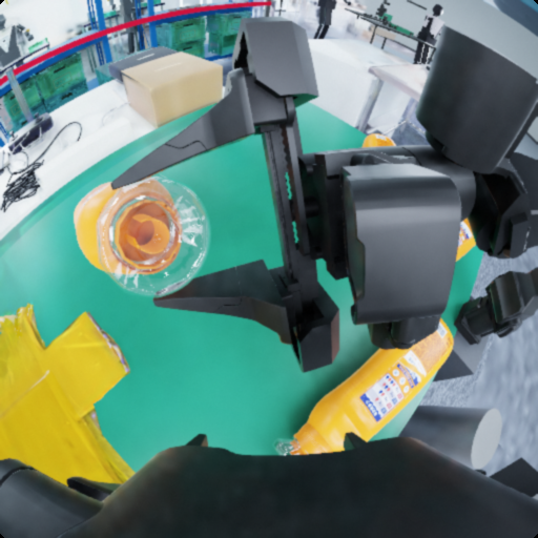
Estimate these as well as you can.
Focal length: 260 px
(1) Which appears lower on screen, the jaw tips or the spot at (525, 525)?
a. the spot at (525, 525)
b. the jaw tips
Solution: a. the spot at (525, 525)
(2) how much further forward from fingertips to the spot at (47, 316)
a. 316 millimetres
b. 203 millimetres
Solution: b. 203 millimetres
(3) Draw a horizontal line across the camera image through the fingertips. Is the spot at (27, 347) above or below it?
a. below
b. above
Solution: b. above
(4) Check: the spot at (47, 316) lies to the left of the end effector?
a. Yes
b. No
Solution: a. Yes
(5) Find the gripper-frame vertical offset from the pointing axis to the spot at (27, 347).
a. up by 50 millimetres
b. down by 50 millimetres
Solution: b. down by 50 millimetres
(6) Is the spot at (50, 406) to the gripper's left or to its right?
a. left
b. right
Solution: a. left
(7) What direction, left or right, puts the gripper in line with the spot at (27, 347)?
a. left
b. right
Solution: a. left
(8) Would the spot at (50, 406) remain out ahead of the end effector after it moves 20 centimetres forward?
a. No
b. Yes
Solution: a. No
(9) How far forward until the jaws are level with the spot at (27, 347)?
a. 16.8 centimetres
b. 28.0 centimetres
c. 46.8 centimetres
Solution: a. 16.8 centimetres
